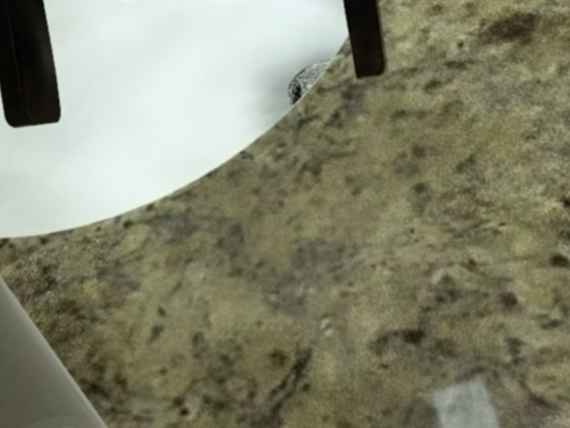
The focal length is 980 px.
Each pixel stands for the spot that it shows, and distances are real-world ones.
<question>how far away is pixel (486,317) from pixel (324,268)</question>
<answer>About 6.6 cm apart.</answer>
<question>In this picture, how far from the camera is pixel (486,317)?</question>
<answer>I'd say 35.6 cm.</answer>
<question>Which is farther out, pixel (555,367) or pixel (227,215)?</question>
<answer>Pixel (227,215) is further away.</answer>
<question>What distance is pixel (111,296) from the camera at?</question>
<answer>Around 40.2 cm.</answer>
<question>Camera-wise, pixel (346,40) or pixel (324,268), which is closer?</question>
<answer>Pixel (324,268).</answer>
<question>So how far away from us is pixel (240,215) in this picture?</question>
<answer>The depth is 41.4 cm.</answer>
